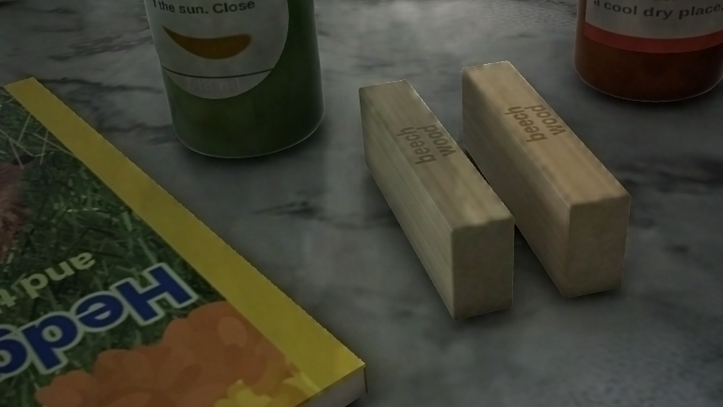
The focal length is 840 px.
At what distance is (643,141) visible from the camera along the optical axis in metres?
0.25

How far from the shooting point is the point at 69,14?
0.38 metres

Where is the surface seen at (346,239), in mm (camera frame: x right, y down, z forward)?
(-4, 9, 216)

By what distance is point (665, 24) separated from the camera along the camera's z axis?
250mm

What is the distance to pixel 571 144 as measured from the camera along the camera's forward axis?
199mm

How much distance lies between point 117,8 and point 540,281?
10.16 inches

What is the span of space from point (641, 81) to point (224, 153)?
0.13m

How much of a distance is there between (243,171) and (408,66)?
8.6 cm

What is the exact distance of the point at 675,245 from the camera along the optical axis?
0.20m

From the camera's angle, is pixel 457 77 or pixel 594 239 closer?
pixel 594 239

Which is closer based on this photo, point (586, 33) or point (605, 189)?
point (605, 189)

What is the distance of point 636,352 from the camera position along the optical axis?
0.576 feet

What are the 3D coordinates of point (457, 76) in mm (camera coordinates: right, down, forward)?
(34, -44, 294)

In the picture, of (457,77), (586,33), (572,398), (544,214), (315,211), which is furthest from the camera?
(457,77)

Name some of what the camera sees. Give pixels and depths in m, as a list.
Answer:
- wooden block (504, 122): 0.211 m

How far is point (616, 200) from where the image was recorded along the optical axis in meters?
0.18

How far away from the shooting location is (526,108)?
0.707ft

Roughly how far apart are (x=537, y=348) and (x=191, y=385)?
72mm
